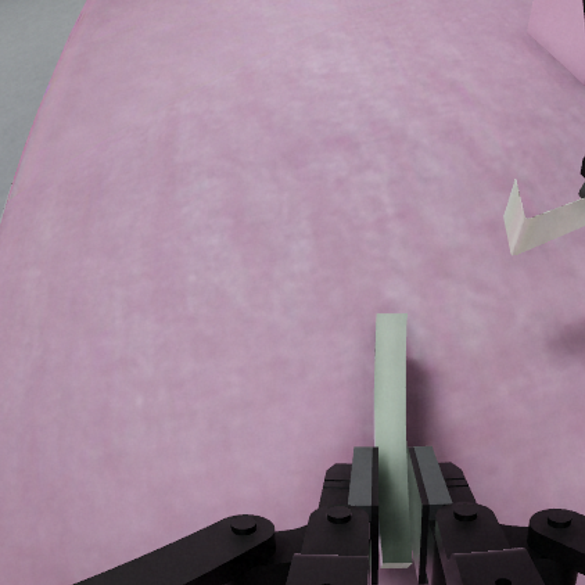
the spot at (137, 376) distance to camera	19 cm
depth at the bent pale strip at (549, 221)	15 cm
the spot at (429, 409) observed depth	17 cm
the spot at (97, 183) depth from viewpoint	25 cm
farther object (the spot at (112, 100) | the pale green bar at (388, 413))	the spot at (112, 100)
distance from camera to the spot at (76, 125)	29 cm
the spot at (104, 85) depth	31 cm
